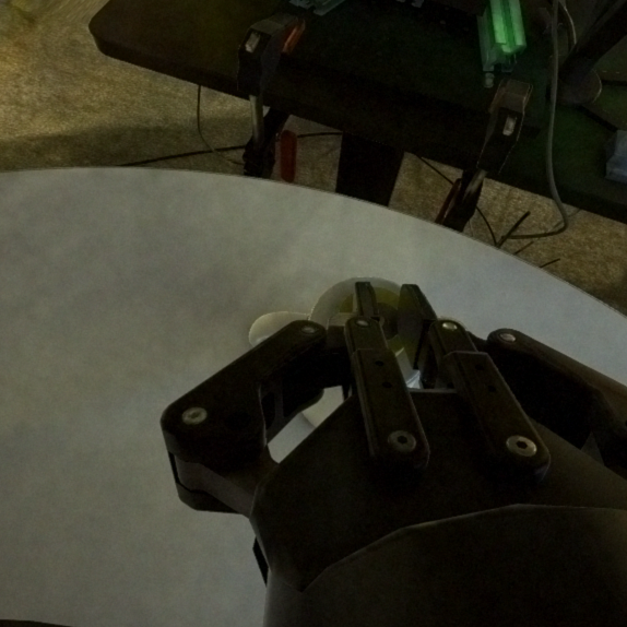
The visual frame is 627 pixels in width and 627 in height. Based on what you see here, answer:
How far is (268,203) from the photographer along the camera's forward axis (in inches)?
13.83

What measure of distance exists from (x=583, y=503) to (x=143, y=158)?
1.48 meters

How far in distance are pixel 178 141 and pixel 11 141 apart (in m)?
0.52

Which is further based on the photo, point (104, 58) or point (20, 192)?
point (104, 58)

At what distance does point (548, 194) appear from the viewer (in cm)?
35.8

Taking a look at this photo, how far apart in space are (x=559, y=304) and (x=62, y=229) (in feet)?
1.39

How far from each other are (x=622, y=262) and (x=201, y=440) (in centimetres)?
153.7

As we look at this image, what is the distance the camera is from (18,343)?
0.29m

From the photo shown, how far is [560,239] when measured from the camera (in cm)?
122.9

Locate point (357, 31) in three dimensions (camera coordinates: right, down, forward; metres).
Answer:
(0.047, -0.287, 0.404)

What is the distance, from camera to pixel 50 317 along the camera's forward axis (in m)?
0.30

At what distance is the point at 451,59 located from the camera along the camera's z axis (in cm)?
39.2

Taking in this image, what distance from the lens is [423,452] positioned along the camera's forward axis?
0.241ft

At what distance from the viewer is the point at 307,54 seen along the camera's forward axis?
387mm

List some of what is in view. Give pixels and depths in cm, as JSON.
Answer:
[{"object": "cord", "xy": [566, 222], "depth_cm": 34.5}]

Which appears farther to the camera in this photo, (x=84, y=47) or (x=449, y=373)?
(x=84, y=47)

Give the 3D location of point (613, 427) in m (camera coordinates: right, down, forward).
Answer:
(0.073, 0.028, 0.087)

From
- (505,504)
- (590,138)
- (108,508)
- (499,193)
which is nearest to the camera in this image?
(505,504)
